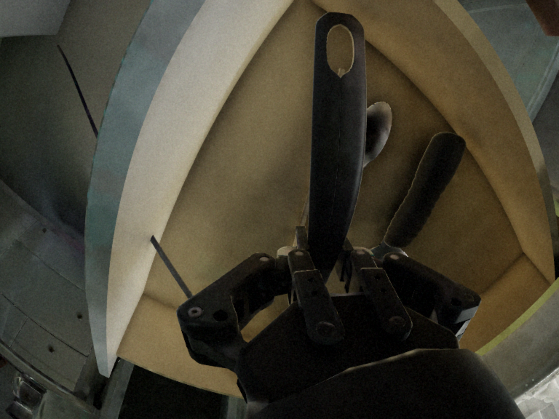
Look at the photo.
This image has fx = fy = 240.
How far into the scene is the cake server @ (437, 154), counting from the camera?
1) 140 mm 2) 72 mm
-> 1
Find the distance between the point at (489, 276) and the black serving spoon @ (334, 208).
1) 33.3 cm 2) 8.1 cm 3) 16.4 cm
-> 1
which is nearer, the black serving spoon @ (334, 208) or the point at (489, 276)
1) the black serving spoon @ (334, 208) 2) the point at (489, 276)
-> 1
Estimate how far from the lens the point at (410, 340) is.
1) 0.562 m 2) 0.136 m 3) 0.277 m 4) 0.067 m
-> 4
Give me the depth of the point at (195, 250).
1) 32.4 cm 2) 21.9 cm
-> 2
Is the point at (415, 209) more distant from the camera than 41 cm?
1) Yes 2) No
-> 2
